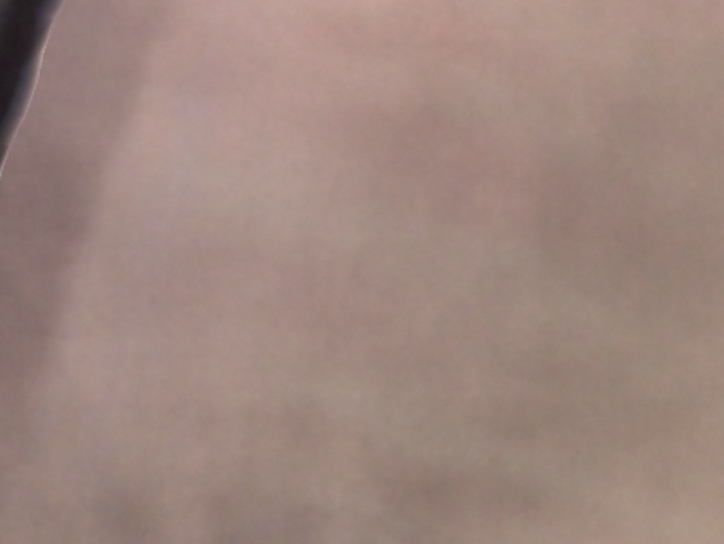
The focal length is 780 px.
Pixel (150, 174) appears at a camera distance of 2.8 inches.
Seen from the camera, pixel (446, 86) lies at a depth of 2.8 inches.
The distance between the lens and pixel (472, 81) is 2.8 inches.
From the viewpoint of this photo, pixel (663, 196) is 2.9 inches away.
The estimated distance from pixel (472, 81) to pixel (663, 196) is 0.8 inches.
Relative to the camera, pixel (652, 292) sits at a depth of 3.0 inches.
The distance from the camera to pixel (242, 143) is 2.8 inches.
